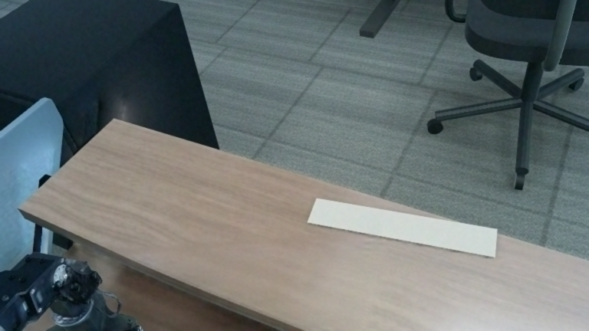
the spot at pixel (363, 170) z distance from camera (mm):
1878
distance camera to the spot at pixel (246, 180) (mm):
717
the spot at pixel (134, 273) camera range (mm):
787
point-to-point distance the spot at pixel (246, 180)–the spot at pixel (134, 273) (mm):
229
